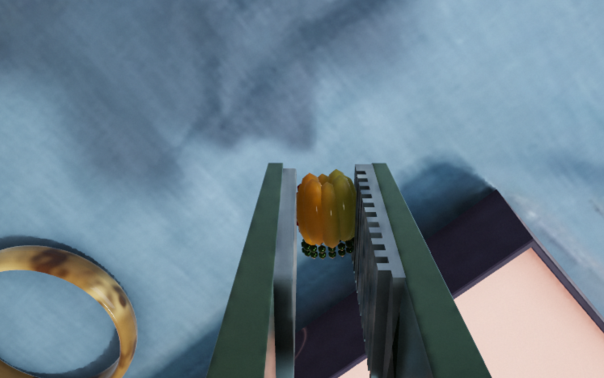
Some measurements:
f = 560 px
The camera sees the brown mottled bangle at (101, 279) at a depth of 7 inches.
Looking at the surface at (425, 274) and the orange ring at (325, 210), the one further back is the orange ring at (325, 210).
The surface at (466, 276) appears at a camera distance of 6 inches.
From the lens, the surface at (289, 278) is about 3 inches away.
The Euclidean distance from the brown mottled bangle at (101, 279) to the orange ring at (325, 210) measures 4 inches.
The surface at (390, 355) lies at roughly 3 inches from the camera.
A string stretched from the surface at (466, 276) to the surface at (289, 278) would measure 3 inches.
